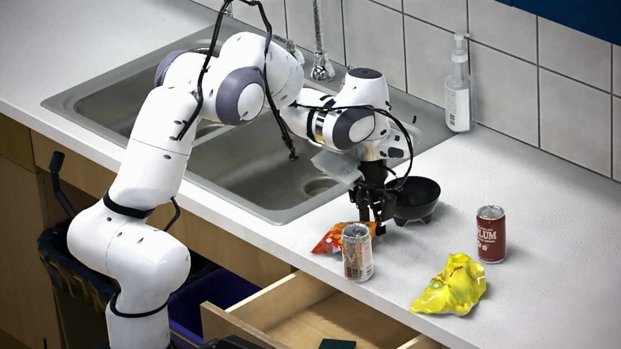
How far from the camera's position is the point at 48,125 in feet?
16.29

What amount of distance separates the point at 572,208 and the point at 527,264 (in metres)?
0.23

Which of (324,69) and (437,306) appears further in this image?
(324,69)

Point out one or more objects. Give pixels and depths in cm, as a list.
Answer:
- red soda can [494,254]: 431.0 cm
- silver soda can [351,240]: 425.1 cm
- faucet spout [318,25]: 499.1 cm
- yellow chip bag [465,276]: 420.5 cm
- clear soap pump bottle [456,120]: 477.3 cm

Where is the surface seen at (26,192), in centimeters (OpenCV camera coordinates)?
(-68.0, 4.2, 524.2)

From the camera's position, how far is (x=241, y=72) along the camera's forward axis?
3.86 meters

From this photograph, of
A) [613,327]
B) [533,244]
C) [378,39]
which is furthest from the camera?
[378,39]

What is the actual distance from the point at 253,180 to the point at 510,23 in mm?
712

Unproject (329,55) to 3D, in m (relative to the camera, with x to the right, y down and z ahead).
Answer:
(0.044, -0.280, 5.143)

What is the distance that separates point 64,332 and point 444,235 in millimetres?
1256

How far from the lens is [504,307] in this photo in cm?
419.0

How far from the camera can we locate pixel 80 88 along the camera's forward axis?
200.71 inches

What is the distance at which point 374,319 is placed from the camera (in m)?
4.46

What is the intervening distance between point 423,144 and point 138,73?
31.05 inches

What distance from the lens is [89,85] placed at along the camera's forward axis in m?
5.11

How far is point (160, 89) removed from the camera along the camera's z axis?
3.84 metres

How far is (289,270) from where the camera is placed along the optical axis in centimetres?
451.5

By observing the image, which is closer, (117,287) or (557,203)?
(117,287)
